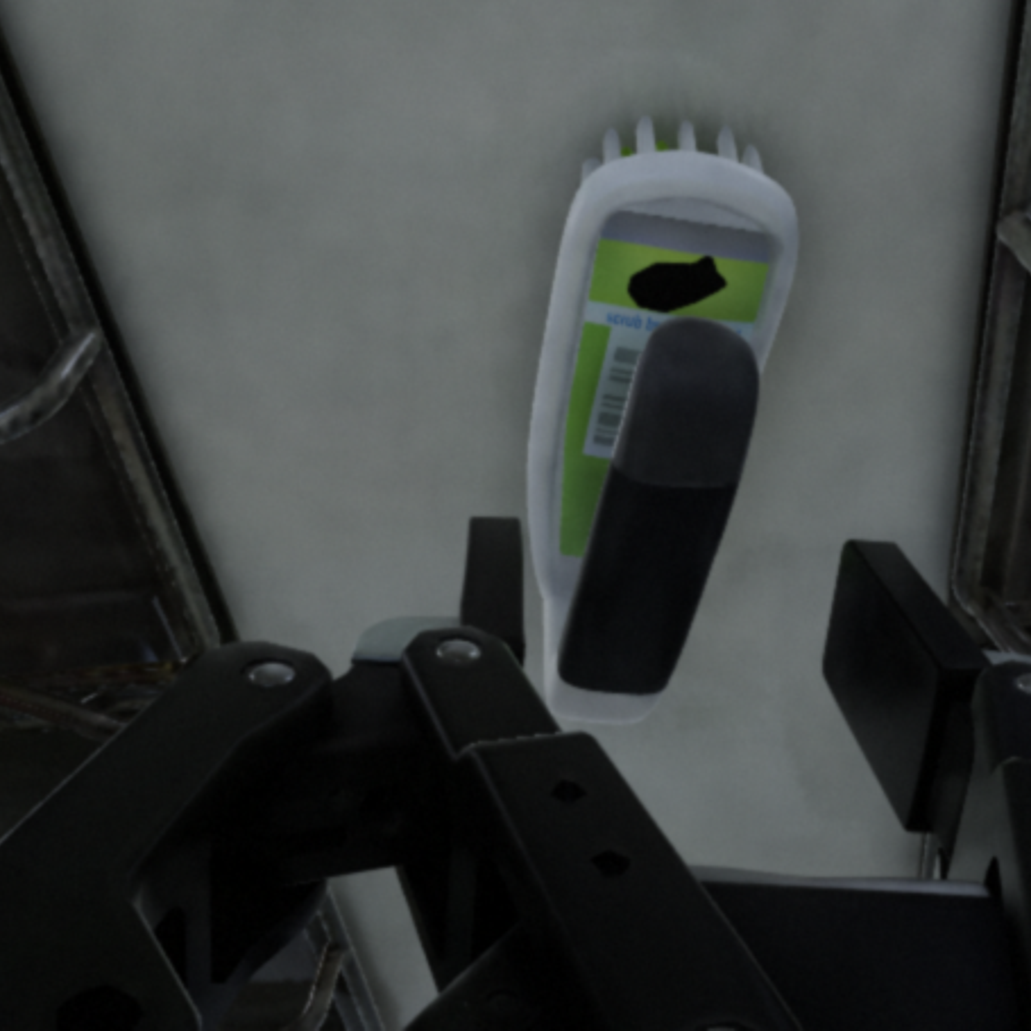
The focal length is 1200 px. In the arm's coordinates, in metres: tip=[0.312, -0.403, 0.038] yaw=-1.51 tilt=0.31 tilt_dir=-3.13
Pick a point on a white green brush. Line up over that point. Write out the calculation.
White green brush: at (685, 350)
Spot straight below the gripper: (660, 526)
Error right in the picture: about 0.000 m
Error up in the picture: about 0.028 m
Picture right, in the arm's axes = (cos(yaw), sin(yaw)) = (cos(-1.51), sin(-1.51)) = (0.061, -0.998)
Picture up, in the arm's axes = (-sin(yaw), cos(yaw)) = (0.998, 0.061)
Move = error right * picture right + error up * picture up = 0.000 * (0.061, -0.998) + 0.028 * (0.998, 0.061) = (0.028, 0.002) m
Target = tip + move = (0.312, -0.403) + (0.028, 0.002) = (0.340, -0.401) m
Length of the move = sqrt(0.028^2 + 0.002^2) = 0.028 m
Lined up before the move (within 0.02 m)? 0.028 >= 0.02, so no
